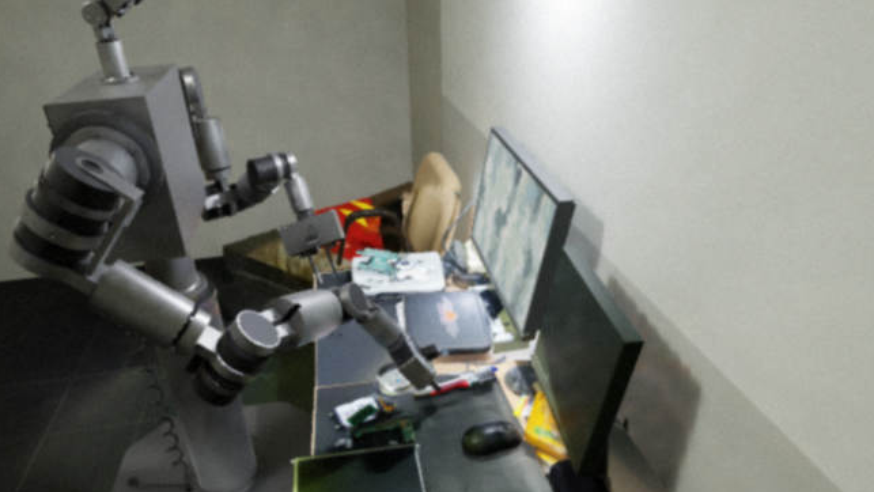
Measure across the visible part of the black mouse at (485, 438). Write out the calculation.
Real span ≈ 11.7 cm
Endpoints: (461, 445), (519, 430)
Apparent span = √((519 − 461)² + (445 − 430)²) = 60 px
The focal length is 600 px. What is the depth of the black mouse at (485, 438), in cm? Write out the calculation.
Distance from the camera = focal length × real span ÷ apparent span = 600 × 11.7 ÷ 60 = 117.0 cm
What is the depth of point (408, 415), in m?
1.265
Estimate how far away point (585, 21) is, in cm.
114.9
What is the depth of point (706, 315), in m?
0.886
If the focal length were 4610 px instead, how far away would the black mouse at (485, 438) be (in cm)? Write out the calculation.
Distance from the camera = focal length × real span ÷ apparent span = 4610 × 11.7 ÷ 60 = 899.0 cm
